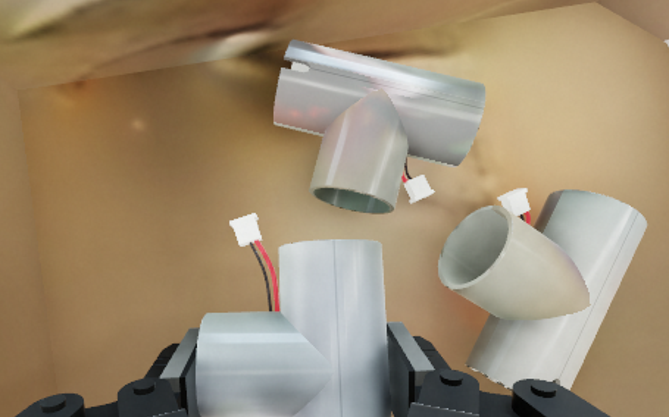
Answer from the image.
Give me the depth of the grey plastic housing @ <256, 360>. Round it. Spell it out.
twelve centimetres
Give me the depth of the spot at <116, 90>. Round it. Spell it out.
nineteen centimetres
Give me the depth of the spot at <491, 251>. Round it. Spell it out.
eighteen centimetres
Give me the depth of the spot at <69, 182>. Round it. Spell it out.
eighteen centimetres
Give me the depth of the spot at <643, 329>. Round it. Spell it out.
nineteen centimetres
Give me the depth of the spot at <483, 196>. Round it. Spell it out.
nineteen centimetres
